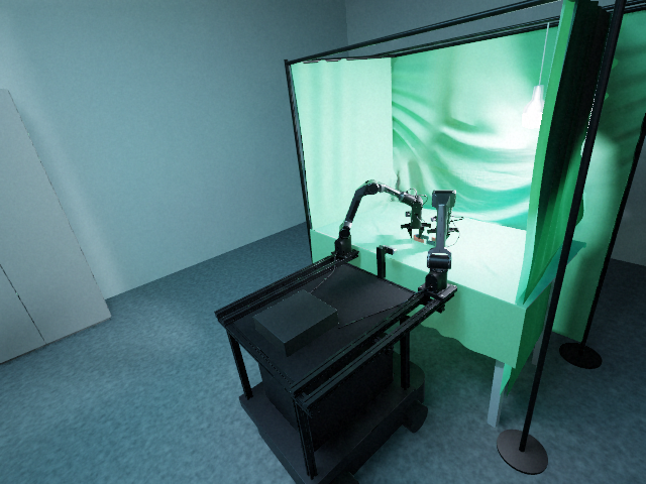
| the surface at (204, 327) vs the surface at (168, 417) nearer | The surface at (168, 417) |
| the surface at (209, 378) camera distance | 2.08 m |
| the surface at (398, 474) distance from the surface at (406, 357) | 0.51 m |
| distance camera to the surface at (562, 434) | 1.54 m |
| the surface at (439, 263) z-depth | 1.35 m |
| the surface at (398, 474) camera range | 1.46 m |
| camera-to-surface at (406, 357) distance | 1.47 m |
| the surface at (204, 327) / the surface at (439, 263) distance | 1.95 m |
